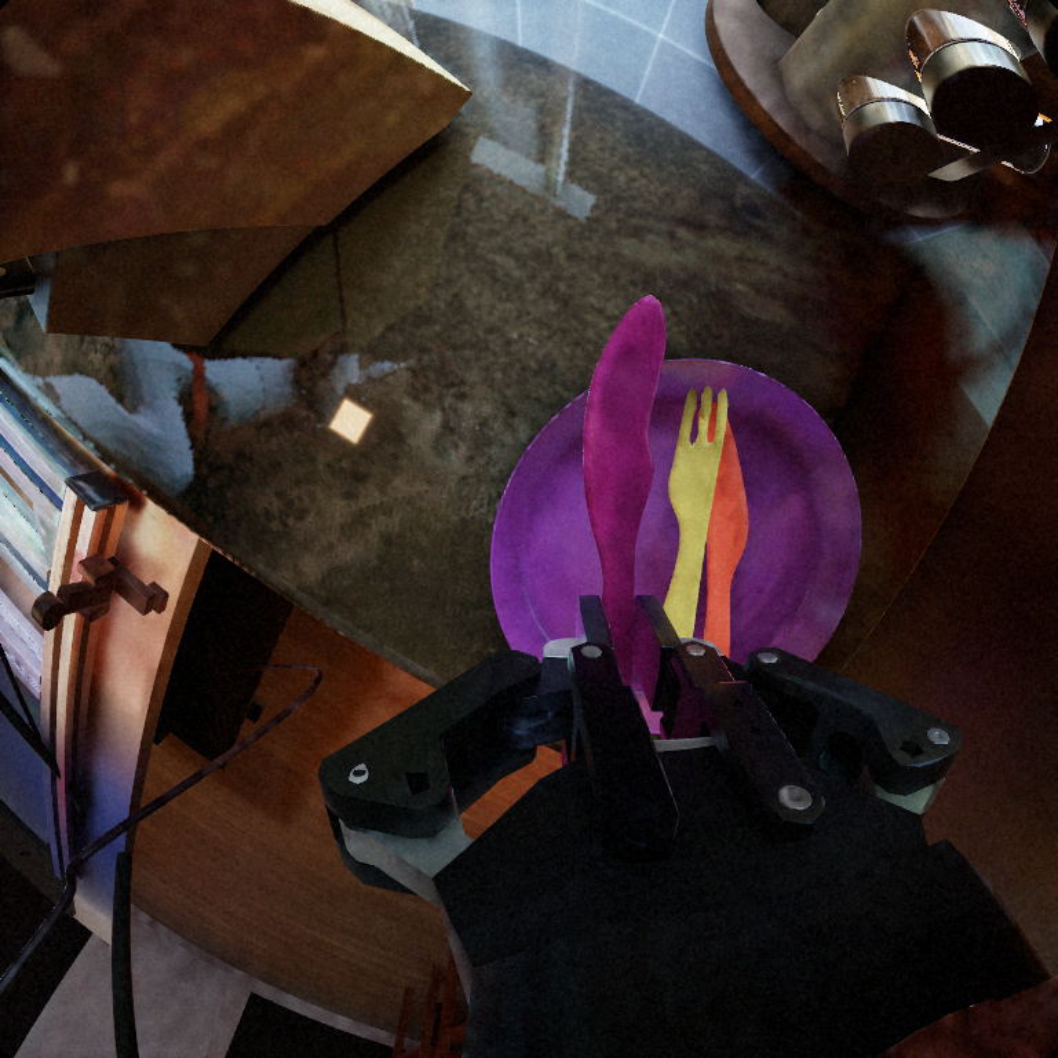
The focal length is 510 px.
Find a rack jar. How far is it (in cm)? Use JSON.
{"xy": [947, 130], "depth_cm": 9.6}
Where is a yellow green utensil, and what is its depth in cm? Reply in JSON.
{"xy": [693, 509], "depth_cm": 22.8}
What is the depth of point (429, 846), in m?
0.071
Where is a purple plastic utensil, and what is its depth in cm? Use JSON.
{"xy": [616, 420], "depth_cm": 14.3}
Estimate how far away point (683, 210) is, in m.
0.204
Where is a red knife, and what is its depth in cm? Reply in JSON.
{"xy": [721, 531], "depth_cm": 22.8}
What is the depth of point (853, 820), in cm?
6.4
